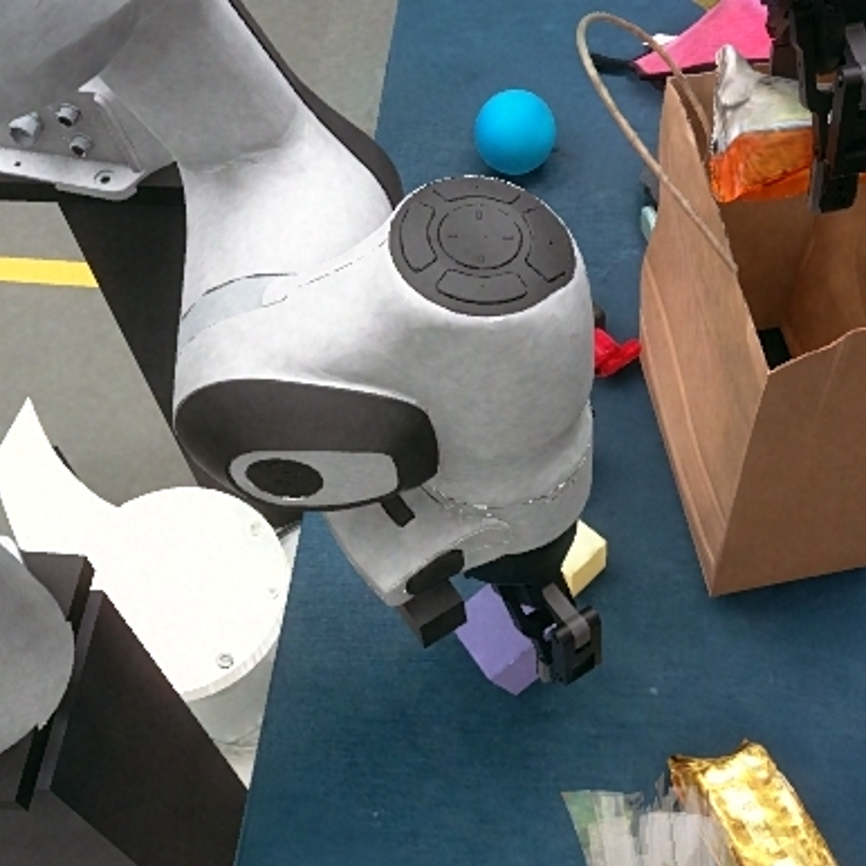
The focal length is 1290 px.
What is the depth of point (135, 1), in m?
0.382
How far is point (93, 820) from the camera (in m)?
0.882
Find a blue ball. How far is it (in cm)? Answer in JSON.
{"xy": [521, 122], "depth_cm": 97.2}
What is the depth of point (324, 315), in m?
0.497
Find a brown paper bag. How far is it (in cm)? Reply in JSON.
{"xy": [766, 483], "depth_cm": 71.5}
